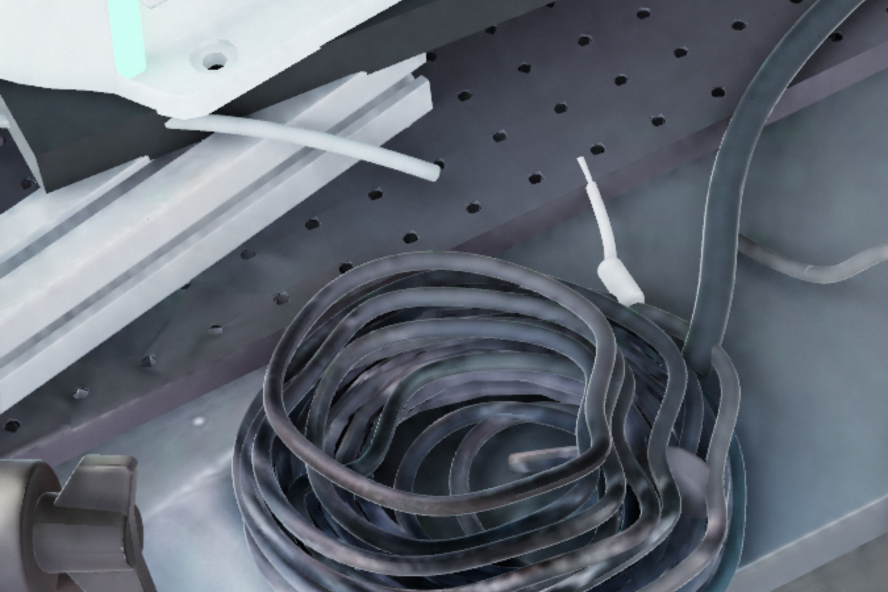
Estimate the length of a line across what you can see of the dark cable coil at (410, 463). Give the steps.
True size ≈ 16.5 cm
Endpoints: (231, 463), (743, 463)
Size in the image = 743 - 231 = 512 px
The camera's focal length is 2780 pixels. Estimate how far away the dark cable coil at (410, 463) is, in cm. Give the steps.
Depth = focal length * true size / size in the image = 2780 * 16.5 / 512 = 89.6 cm
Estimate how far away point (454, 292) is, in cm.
91.8
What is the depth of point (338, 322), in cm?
92.1
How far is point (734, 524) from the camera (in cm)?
88.6
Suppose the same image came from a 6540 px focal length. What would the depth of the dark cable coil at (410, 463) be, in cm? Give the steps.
Depth = focal length * true size / size in the image = 6540 * 16.5 / 512 = 210.8 cm
